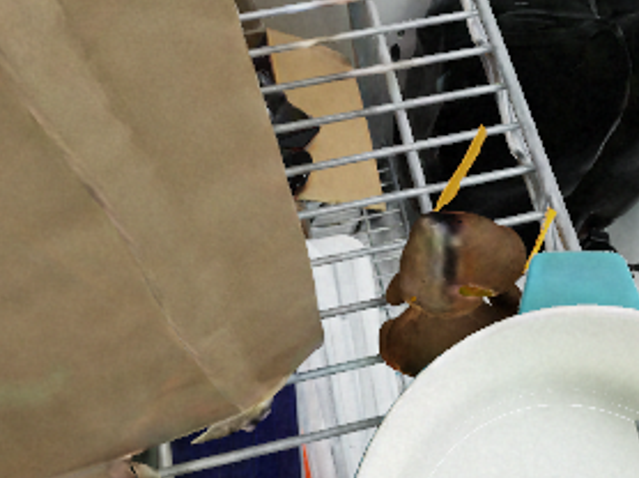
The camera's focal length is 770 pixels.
1. Please determine how far apart the brown toy at x=463, y=276 and the spot at pixel x=196, y=332 are.
Options: 8 centimetres | 5 centimetres
8 centimetres
2. The brown toy at x=463, y=276 — depth?
Options: 23 centimetres | 33 centimetres
23 centimetres
3. Checking: how far is the spot at pixel x=196, y=332 from my camera right now?
Options: 10 centimetres | 21 centimetres
21 centimetres
4. Say whether the spot at pixel x=191, y=414 sits closer to the lens than the spot at pixel x=79, y=95 does.
Options: No | Yes
No
5. need distance the spot at pixel x=511, y=338 to the spot at pixel x=366, y=458
Options: 22 centimetres | 46 centimetres | 11 centimetres | 5 centimetres
5 centimetres
6. How far from the camera would you say the spot at pixel x=366, y=458 is?
Options: 34 centimetres | 19 centimetres | 63 centimetres
19 centimetres
7. Compute the norm of the vector from the spot at pixel x=334, y=453 to the spot at pixel x=79, y=95.
Options: 135 centimetres | 86 centimetres | 35 centimetres | 55 centimetres
55 centimetres
